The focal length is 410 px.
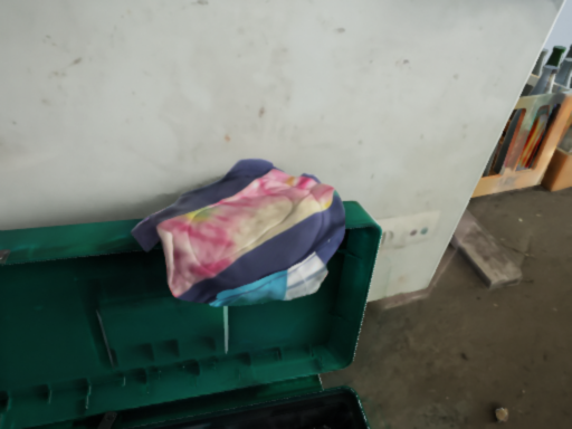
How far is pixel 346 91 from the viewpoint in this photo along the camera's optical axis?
42.8cm

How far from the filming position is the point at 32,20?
0.295 meters

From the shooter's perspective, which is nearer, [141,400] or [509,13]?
[509,13]

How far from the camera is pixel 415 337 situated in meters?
0.770

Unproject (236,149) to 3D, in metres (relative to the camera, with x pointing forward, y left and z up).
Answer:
(0.422, 0.051, 0.068)

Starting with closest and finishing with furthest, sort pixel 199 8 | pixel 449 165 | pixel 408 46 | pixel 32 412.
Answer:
1. pixel 199 8
2. pixel 408 46
3. pixel 32 412
4. pixel 449 165

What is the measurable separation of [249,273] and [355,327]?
201mm

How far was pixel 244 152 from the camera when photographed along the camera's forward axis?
1.405 feet

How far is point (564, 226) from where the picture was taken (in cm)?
100.3

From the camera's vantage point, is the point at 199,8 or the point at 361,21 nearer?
the point at 199,8

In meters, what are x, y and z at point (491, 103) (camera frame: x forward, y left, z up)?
(0.518, -0.260, 0.141)

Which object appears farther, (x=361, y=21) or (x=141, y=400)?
(x=141, y=400)

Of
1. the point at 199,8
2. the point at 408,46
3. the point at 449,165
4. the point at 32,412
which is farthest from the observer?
the point at 449,165

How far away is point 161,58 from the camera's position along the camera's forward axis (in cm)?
34.2

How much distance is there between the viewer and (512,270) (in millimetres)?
865

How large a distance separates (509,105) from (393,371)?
470mm

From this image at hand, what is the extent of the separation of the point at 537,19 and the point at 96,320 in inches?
23.27

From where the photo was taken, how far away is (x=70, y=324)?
1.412 feet

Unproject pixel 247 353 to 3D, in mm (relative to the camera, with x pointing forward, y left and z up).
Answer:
(529, 50, -180)

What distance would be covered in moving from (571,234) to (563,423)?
50.7cm

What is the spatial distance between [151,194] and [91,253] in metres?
0.090

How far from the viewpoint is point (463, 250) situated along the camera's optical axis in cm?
92.7

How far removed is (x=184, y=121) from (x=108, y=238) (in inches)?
5.04
